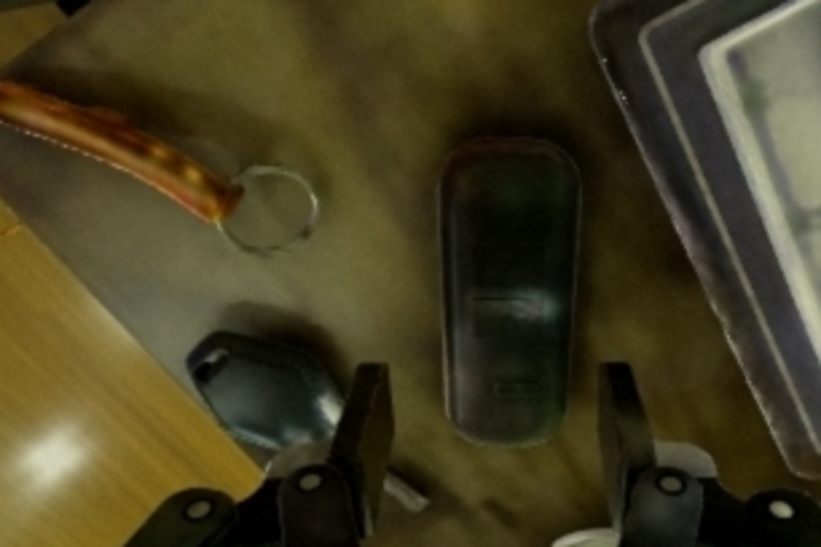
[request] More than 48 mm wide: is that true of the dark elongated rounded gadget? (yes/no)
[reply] No
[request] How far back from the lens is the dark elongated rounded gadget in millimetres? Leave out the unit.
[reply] 176
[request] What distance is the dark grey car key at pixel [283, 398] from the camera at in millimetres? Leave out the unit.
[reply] 200
